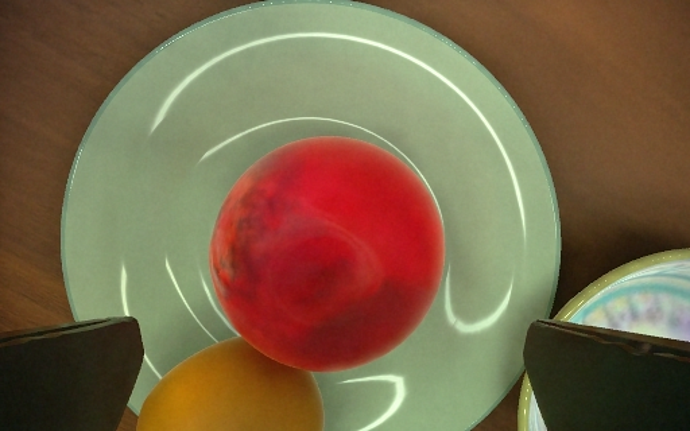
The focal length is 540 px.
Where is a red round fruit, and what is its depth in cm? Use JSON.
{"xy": [364, 245], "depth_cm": 14.4}
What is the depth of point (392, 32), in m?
0.187
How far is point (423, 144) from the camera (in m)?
0.204
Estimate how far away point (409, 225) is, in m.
0.151
